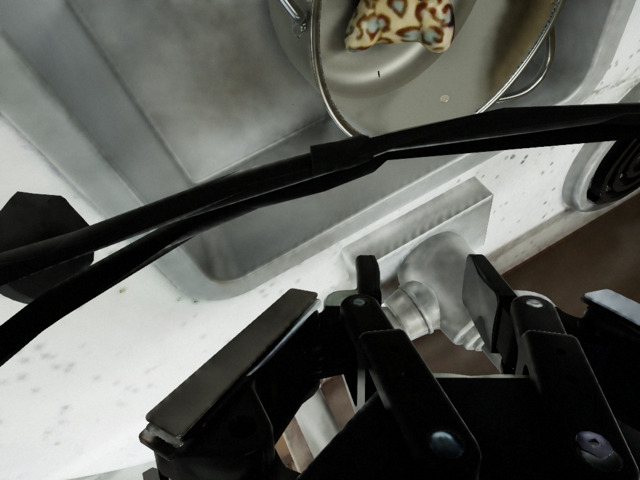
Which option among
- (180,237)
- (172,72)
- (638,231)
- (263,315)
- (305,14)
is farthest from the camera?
(638,231)

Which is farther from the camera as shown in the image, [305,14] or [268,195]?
[305,14]

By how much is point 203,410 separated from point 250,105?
0.571ft

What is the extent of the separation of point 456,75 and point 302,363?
181 mm

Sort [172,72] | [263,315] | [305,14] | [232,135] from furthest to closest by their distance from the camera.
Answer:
[232,135]
[172,72]
[305,14]
[263,315]

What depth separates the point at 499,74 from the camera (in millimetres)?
209

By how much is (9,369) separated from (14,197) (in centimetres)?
15.1

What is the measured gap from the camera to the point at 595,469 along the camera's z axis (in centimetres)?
6.6

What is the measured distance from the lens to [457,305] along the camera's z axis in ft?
0.678

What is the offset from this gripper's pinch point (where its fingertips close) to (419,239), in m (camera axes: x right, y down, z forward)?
(0.014, -0.014, 0.056)

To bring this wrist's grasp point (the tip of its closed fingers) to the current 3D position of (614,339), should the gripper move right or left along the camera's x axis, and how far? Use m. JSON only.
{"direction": "right", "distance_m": 0.037}

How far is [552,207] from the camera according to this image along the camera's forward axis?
323mm

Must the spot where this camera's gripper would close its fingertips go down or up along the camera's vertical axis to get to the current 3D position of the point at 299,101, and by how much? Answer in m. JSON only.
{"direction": "up", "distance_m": 0.091}

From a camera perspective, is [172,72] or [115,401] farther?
[115,401]

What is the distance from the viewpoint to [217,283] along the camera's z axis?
0.647 ft

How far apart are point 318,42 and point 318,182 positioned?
98 mm

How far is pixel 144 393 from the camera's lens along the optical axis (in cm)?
23.8

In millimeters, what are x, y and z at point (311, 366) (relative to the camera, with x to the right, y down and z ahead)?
(-2, 37, 121)

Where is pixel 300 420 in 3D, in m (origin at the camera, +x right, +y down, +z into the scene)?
(-0.015, 0.136, 0.310)

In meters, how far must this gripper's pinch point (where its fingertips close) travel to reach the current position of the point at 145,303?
0.123

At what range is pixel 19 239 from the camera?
0.212 feet

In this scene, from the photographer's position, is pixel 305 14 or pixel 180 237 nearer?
pixel 180 237

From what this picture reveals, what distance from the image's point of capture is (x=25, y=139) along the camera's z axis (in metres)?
0.119

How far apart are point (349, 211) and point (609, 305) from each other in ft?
0.403

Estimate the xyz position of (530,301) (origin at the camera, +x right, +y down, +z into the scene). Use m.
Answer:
(0.062, 0.018, 0.122)

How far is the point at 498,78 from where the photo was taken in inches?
8.23

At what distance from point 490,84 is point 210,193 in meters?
0.196
